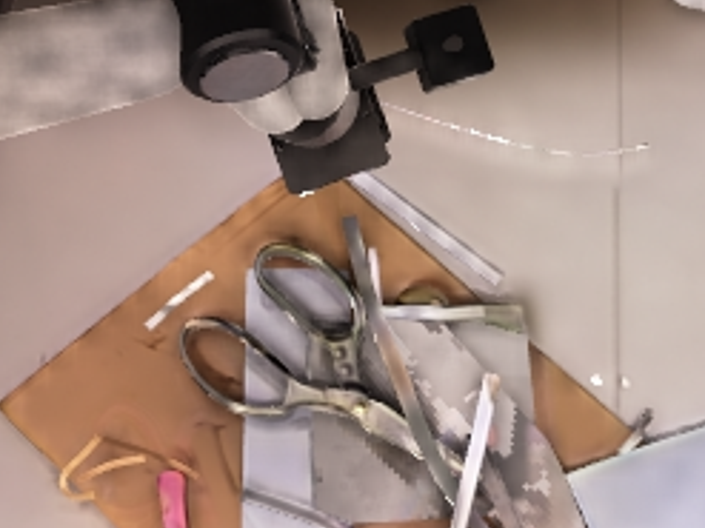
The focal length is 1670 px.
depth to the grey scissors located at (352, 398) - 107.5 cm
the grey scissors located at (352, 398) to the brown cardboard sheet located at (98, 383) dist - 16.8 cm
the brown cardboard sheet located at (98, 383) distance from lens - 109.0 cm
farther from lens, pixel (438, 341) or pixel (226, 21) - pixel (438, 341)
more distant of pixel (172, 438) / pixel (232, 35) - pixel (172, 438)
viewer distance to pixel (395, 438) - 106.3 cm
